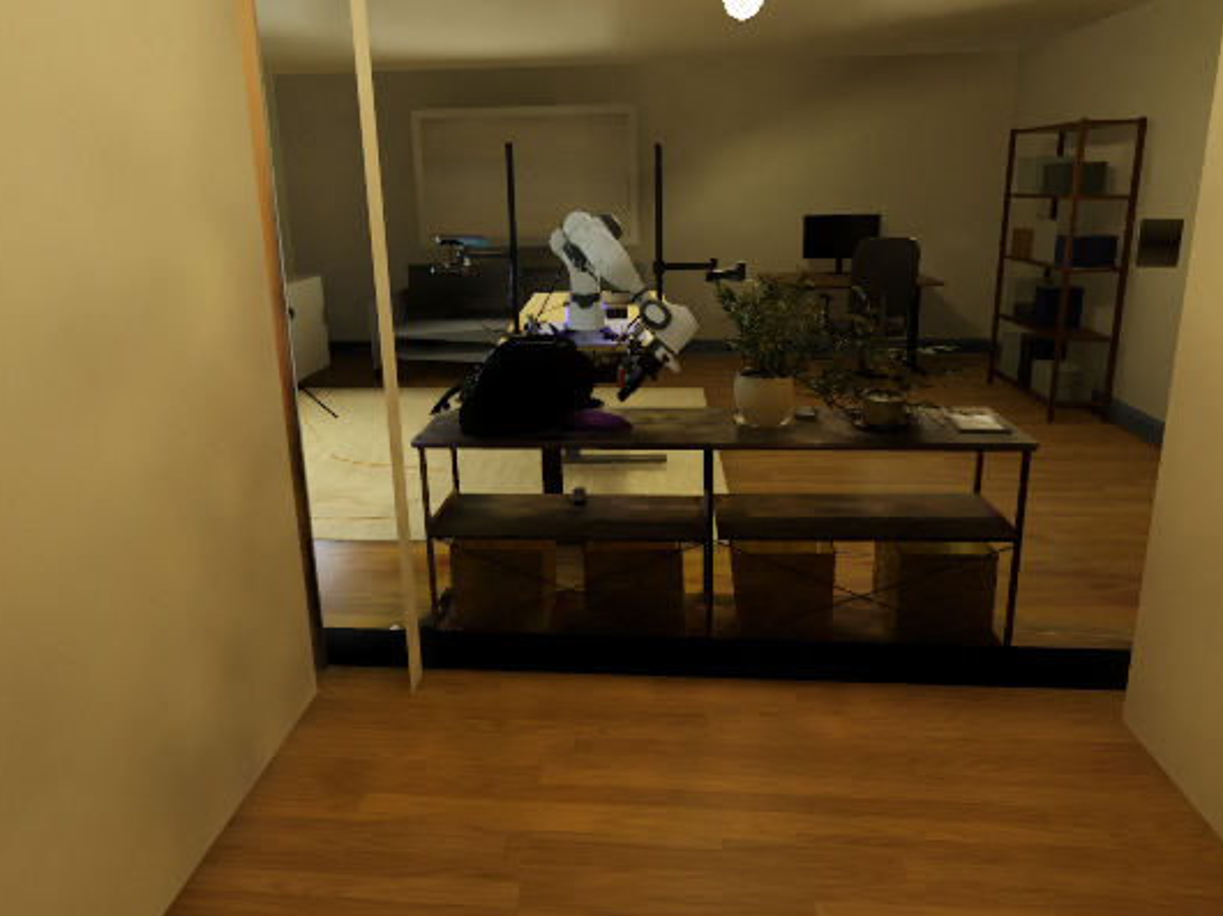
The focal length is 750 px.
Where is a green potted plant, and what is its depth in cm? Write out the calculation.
Position in the image: (771, 381)
Endpoints: (775, 272), (793, 401)
Size in pixels = √((793 − 775)² + (401 − 272)²) = 130 px
Real size ≈ 38.8 cm
Distance = focal length × real size / size in pixels = 750 × 38.8 / 130 = 223.8 cm
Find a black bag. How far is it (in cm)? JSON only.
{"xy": [550, 372], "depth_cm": 217.7}
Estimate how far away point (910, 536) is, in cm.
220.8
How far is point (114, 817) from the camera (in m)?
1.464
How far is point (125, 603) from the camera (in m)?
1.496
